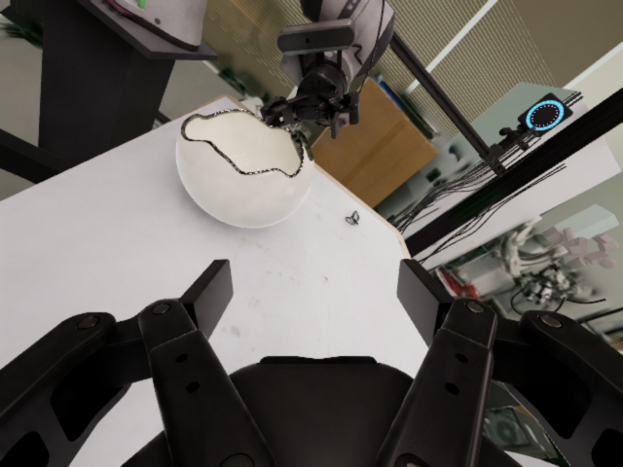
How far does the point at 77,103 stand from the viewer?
0.449 meters

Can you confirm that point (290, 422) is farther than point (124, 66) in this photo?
No

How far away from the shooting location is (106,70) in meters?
0.410

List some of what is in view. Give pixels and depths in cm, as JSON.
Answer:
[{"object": "white eggshell shaped bowl", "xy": [247, 169], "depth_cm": 30.9}]

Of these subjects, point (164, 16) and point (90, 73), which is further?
point (90, 73)

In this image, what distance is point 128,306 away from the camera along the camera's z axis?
152 mm

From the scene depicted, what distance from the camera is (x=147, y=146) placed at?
0.806 ft

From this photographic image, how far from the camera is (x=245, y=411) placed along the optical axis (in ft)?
0.136

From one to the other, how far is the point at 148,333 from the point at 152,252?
5.66 inches

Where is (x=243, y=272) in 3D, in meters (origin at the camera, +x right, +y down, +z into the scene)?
(-0.065, 0.038, 0.228)

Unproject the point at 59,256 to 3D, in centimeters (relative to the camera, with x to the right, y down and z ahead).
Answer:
(-15.5, 1.4, 14.5)

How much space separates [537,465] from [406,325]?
0.247m

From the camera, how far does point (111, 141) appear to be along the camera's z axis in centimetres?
48.9

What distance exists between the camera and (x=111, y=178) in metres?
0.198

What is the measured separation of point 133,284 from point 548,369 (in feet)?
0.695

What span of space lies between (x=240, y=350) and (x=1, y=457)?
14.6cm

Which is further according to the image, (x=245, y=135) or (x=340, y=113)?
(x=340, y=113)

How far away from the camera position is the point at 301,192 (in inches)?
8.88
